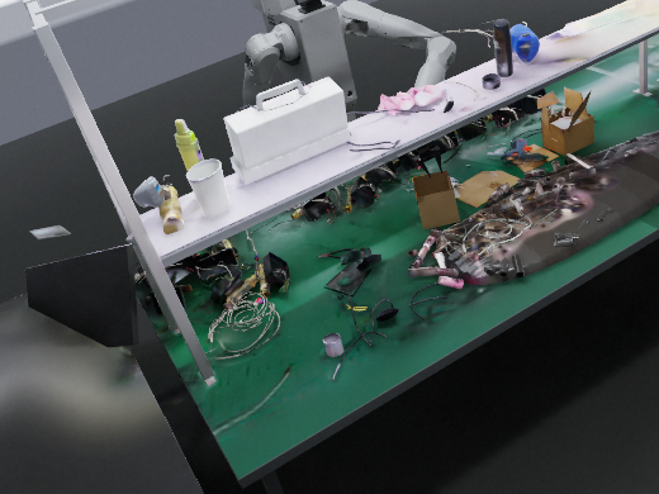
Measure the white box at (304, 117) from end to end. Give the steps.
True size ~ 39.3 cm
Edges: (232, 149), (344, 101)
Size in the image = sqrt((344 - 232)**2 + (149 - 101)**2) = 122 px
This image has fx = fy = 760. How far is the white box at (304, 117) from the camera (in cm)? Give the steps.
Depth = focal length * true size / size in the image = 760 * 39.3 / 122 = 244.8 cm
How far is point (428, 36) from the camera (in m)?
3.131
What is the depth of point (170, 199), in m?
2.352
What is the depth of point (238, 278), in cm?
275.6
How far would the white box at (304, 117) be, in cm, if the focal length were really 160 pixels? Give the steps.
Depth = focal length * true size / size in the image = 160 * 39.3 / 122 = 51.5 cm
